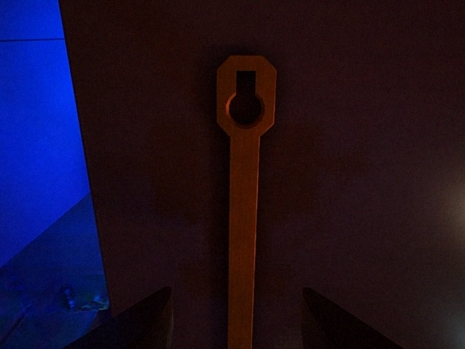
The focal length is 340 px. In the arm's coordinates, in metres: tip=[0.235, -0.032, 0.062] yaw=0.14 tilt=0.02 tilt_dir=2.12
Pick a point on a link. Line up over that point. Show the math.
Link: pixel (241, 160)
Going straight down, the gripper lands at: (234, 253)
Error right in the picture ≈ 0.002 m
Error up in the picture ≈ 0.032 m
Picture right, in the arm's axes = (cos(yaw), sin(yaw)) = (cos(0.14), sin(0.14)) = (0.990, 0.140)
Picture up, in the arm's axes = (-sin(yaw), cos(yaw)) = (-0.140, 0.990)
Move = error right × picture right + error up × picture up = 0.002 × (0.990, 0.140) + 0.032 × (-0.140, 0.990) = (-0.003, 0.032) m
Target = tip + move = (0.235, -0.032) + (-0.003, 0.032) = (0.232, 0.000) m
Distance to move = √((-0.003)² + 0.032²) = 0.032 m
Lined up already (within 0.02 m)? 0.032 ≥ 0.02, so no
